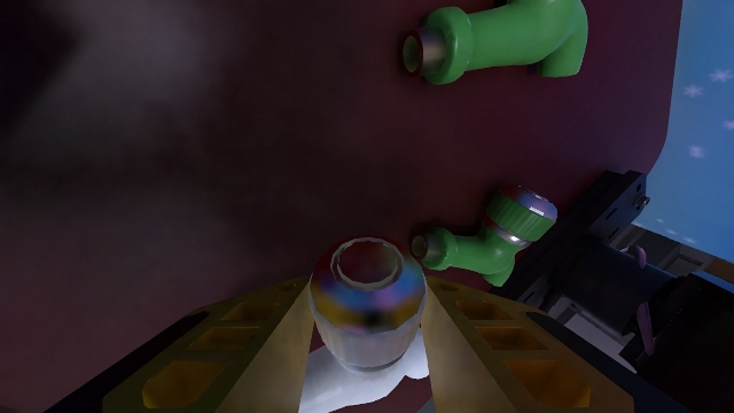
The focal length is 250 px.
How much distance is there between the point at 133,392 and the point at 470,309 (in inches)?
2.91

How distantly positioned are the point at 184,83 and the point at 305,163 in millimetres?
55

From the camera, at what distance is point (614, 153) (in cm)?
23.7

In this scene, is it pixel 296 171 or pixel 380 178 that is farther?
pixel 380 178

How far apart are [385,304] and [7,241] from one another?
5.56 inches

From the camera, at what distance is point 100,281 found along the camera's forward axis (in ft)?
0.36

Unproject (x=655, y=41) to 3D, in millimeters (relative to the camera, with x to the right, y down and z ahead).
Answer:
(225, -128, 191)

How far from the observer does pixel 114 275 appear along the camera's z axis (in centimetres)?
11.0

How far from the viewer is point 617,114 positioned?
212 millimetres

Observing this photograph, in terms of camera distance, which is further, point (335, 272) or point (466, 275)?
point (466, 275)

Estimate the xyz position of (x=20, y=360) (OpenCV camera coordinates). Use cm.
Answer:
(-15.5, 6.9, 10.9)

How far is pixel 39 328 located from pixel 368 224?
15.7cm

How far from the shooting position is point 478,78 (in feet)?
0.47

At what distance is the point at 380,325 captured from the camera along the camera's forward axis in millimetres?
66

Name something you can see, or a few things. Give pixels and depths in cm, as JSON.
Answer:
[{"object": "green faucet", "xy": [451, 51], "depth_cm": 10.0}]

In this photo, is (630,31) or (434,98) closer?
(434,98)

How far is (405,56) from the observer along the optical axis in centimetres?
11.2

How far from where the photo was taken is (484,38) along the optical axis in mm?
104
